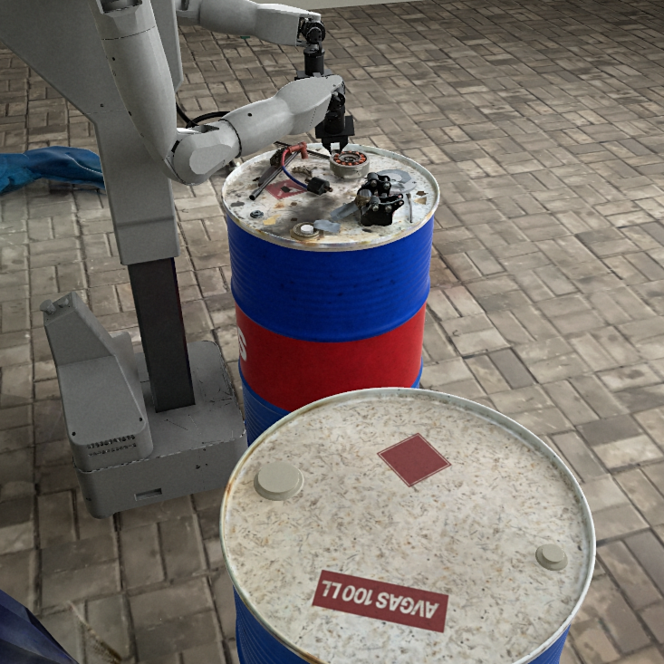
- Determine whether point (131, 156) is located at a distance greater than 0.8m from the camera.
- Yes.
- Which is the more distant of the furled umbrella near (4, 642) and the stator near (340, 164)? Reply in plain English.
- The stator is deeper.
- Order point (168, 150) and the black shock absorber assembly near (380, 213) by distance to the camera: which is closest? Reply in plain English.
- Going with point (168, 150).
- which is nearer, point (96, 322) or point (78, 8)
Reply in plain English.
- The nearer one is point (78, 8).
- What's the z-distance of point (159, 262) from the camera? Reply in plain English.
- 2.08m or so.
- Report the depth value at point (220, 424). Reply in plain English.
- Its depth is about 2.34m.
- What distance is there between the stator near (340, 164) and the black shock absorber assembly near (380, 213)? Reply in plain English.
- 0.29m or so.
